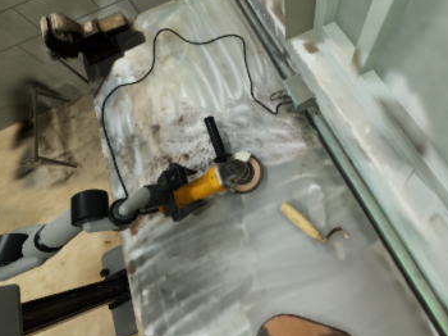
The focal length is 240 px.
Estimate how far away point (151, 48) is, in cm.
96.4
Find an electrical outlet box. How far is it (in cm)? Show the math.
Location: (301, 89)
Edge pixels: (286, 78), (305, 110)
Apparent size = √((305 − 286)² + (110 − 78)²) = 37 px
Physical size ≈ 10.9 cm
Depth = focal length × physical size / apparent size = 240 × 10.9 / 37 = 70.7 cm
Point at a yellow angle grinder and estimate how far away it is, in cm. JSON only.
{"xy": [218, 178], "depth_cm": 64.0}
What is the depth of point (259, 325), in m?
0.591
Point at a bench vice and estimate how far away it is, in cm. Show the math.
Location: (104, 48)
Edge pixels: (73, 45), (98, 19)
Apparent size = √((98 − 73)² + (45 − 19)²) = 36 px
Physical size ≈ 13.7 cm
Depth = focal length × physical size / apparent size = 240 × 13.7 / 36 = 91.3 cm
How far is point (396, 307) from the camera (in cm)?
57.2
